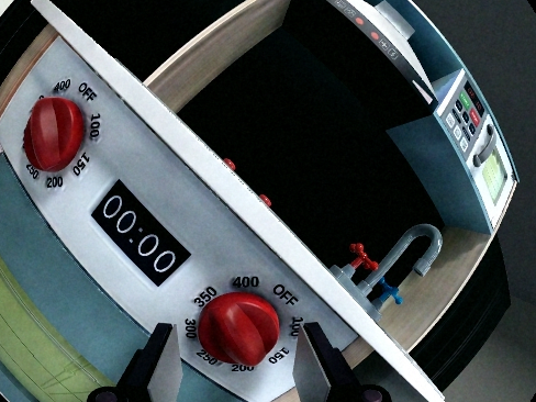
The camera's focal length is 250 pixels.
Operator: You're trying to reach the faucet at [382, 267]. Move left or right?
Robot: right
Operator: The gripper tips — how far from the red tap handle at [359, 246], in cm? Leave out the unit.
Robot: 25.9
Operator: Tell me whether the point at [391, 394] or the point at [108, 247] is closer to the end effector's fingertips.
Robot: point at [108, 247]
Operator: The faucet at [382, 267] — depth, in cm? Leave out the unit.
Robot: 30.6
